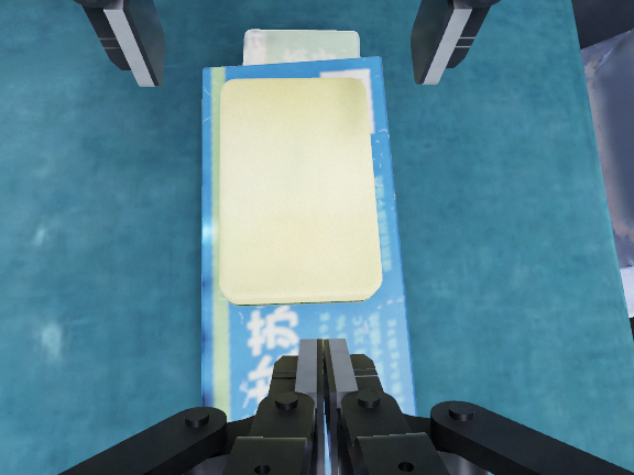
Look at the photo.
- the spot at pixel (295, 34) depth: 33.3 cm.
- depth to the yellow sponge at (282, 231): 23.0 cm.
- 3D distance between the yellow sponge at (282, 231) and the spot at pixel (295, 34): 16.6 cm.
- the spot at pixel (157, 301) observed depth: 31.8 cm.
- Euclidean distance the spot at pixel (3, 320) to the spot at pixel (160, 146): 14.7 cm.
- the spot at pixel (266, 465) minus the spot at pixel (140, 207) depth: -25.6 cm.
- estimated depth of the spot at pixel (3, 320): 31.0 cm.
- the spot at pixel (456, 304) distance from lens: 32.9 cm.
